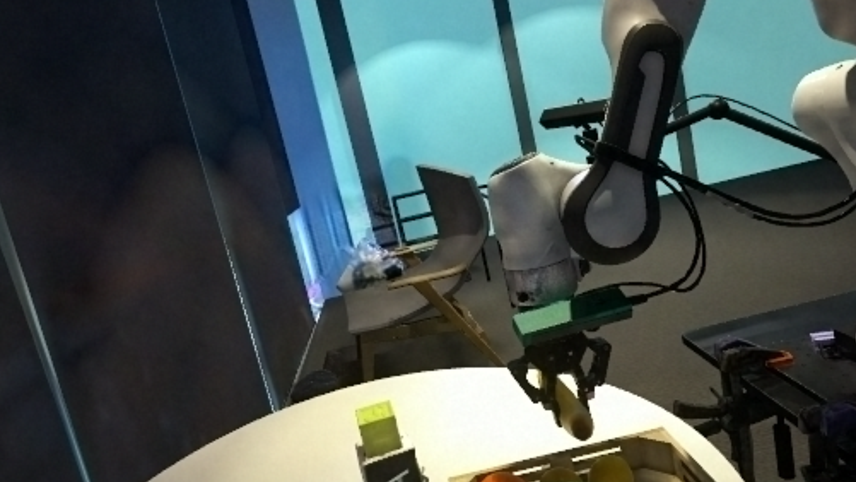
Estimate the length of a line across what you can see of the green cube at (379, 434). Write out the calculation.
Real size ~ 6.9 cm
Opposite edges: (372, 405), (384, 452)
Size in the image = sqrt((384 - 372)**2 + (452 - 405)**2) = 49 px
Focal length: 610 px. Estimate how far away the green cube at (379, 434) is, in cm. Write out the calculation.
Distance = focal length * real size / size in the image = 610 * 6.9 / 49 = 85.9 cm
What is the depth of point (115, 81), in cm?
197.5
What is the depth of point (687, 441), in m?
0.88
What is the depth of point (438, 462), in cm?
96.9
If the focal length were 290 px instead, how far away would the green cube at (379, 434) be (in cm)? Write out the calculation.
Distance = focal length * real size / size in the image = 290 * 6.9 / 49 = 40.8 cm
